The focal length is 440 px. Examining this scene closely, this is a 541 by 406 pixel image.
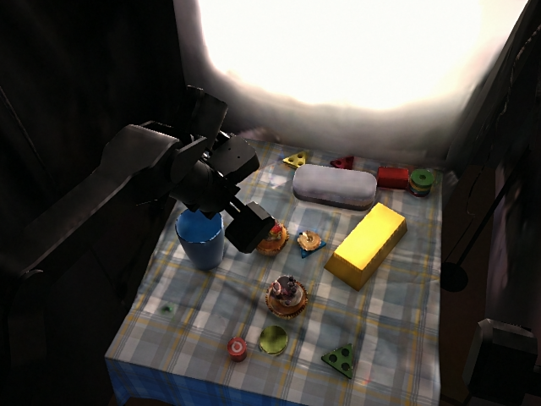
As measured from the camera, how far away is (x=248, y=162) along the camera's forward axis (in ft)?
1.930

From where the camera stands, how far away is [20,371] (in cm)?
33.4

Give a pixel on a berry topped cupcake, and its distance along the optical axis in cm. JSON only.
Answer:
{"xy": [292, 303], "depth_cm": 68.9}

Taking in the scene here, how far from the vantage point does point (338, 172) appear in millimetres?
872

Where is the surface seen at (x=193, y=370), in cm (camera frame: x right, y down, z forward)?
(-11.6, 25.4, 67.6)

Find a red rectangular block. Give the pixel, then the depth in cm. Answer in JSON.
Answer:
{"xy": [390, 180], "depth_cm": 87.6}

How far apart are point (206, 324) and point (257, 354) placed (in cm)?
9.7

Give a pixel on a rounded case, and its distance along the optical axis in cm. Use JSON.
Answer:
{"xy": [313, 185], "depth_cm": 85.3}

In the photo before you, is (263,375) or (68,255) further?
(263,375)

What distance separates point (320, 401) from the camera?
64.5 centimetres

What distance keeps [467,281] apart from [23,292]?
1.591 m

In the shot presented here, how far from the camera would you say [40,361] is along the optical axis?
1.157 feet

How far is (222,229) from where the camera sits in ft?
2.364

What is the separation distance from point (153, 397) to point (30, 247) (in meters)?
0.556

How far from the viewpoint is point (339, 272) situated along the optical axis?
76.3cm

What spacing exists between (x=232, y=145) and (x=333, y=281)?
313 mm

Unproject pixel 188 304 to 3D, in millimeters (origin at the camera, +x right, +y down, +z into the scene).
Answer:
(-136, 170, 743)

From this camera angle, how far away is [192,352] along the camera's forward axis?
2.275 ft

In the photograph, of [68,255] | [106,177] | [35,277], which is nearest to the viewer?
[35,277]

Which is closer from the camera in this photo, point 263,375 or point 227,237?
point 227,237

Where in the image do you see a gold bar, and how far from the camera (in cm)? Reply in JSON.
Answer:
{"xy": [382, 223], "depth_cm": 78.6}

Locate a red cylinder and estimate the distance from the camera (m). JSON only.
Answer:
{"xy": [240, 348], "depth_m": 0.666}
